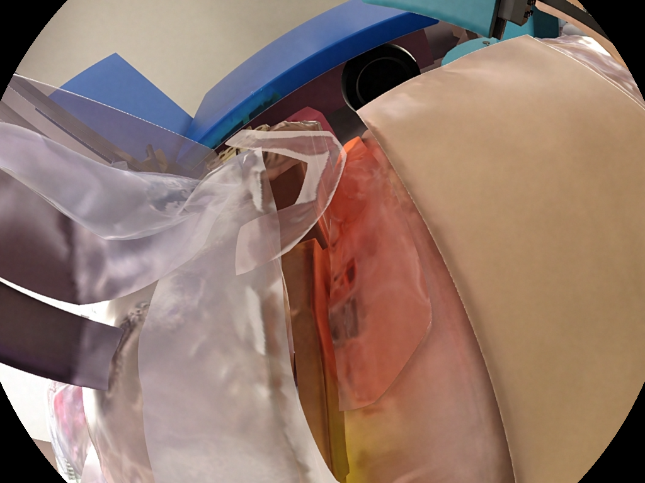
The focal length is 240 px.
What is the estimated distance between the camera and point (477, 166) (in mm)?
145

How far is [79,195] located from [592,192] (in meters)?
0.316

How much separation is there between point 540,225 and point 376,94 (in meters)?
0.945

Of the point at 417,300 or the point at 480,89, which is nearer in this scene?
the point at 417,300

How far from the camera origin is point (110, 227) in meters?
0.088

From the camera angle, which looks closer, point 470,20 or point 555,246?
point 470,20

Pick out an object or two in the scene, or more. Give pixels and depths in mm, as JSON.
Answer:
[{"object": "orange plastic bag", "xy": [365, 268], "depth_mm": 179}]

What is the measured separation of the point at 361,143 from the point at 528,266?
8.82 inches

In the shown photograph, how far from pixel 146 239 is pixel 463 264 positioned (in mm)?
164

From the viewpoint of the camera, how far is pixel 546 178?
115 mm

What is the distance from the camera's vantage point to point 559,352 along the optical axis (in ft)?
0.229

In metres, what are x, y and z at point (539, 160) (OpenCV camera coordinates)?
(0.163, -0.061, 0.123)

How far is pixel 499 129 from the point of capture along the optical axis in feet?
0.500

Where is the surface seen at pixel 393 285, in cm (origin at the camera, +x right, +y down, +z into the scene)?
(4.5, 2.8, 14.7)

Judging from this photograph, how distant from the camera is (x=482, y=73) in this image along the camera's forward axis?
7.85 inches

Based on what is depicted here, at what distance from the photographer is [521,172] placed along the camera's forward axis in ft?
0.415

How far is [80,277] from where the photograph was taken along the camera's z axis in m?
0.062

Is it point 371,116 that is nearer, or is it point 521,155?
point 521,155
